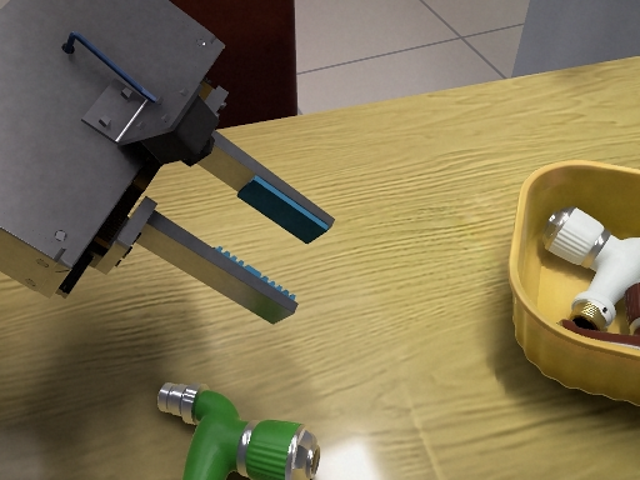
How far is the green faucet seen at 289,446 from me, looking through this camera? Give it in cm.
33.9 cm

If I'm looking through this camera, how far away is the spot at 314,463? Give it in cm.
34.9 cm

How far does the camera sit from the white faucet seen at 575,239? Give it in cm.
44.7 cm

From where the camera stands, is the spot at 504,50 or the spot at 74,95 closer?
The spot at 74,95

Please tell me the depth of the spot at 104,83 as seen from the camera. Give it in cm.
28.9 cm

Say how far the green faucet seen at 289,446 is from the white faucet seen at 575,239. Give it in cm.
24.2 cm

What's the distance between the spot at 138,110 and the spot at 314,463? Give it in cm.
19.9 cm

Range to the spot at 138,110? Give it in cm.
29.1 cm

